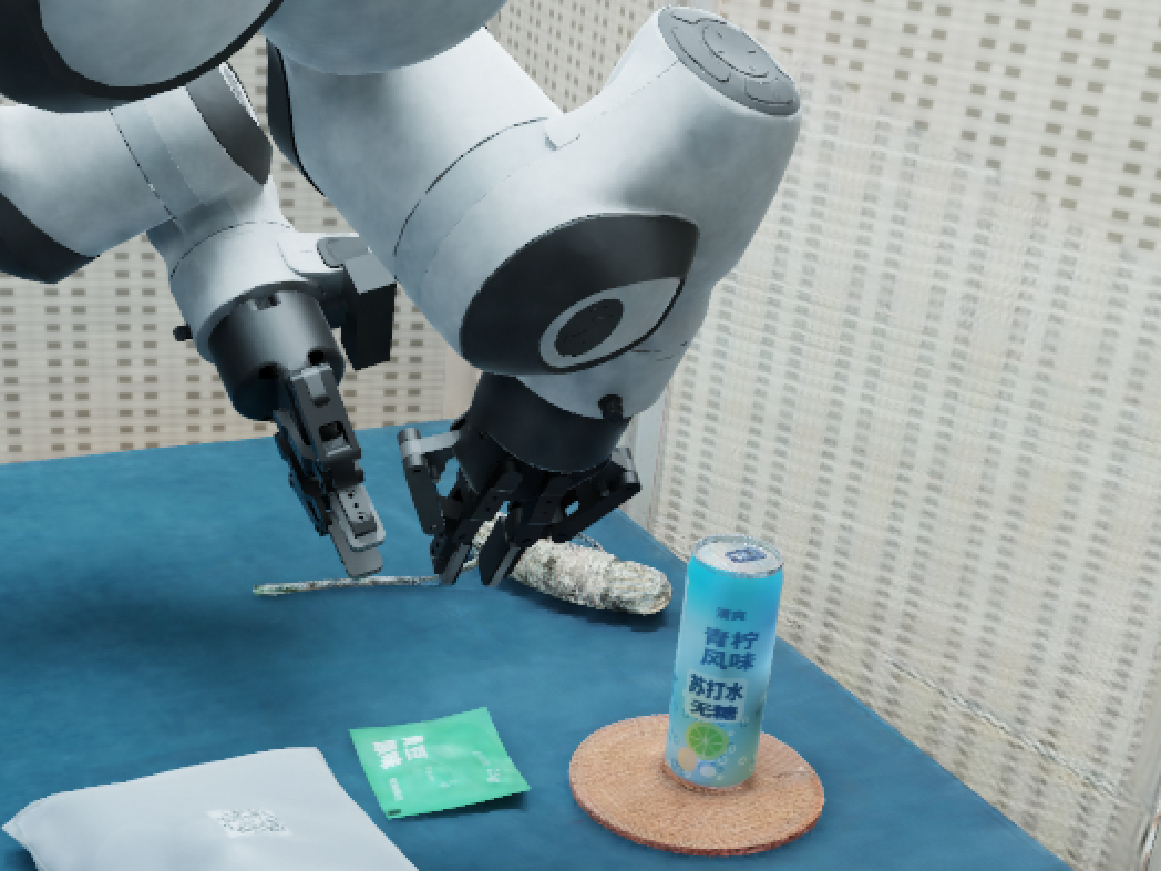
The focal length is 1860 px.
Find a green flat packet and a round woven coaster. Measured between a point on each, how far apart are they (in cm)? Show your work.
Green flat packet: at (426, 779), depth ≈ 111.5 cm
Round woven coaster: at (670, 812), depth ≈ 110.2 cm
Offset in the image plane ≈ 14.6 cm
Depth offset = 111.5 - 110.2 = 1.3 cm
Distance = √(offset in the image plane² + depth offset²) = √(14.6² + 1.3²) = 14.7 cm
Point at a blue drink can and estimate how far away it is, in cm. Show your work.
Location: (723, 583)
Edges: (704, 788), (741, 534)
Span in pixels = √((741 - 704)² + (788 - 534)²) = 257 px
Physical span ≈ 15.4 cm
Depth = focal length · physical span / span in pixels = 1860 · 15.4 / 257 = 111.5 cm
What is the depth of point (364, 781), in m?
1.12
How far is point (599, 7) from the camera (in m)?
1.55
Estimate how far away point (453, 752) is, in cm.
113.9
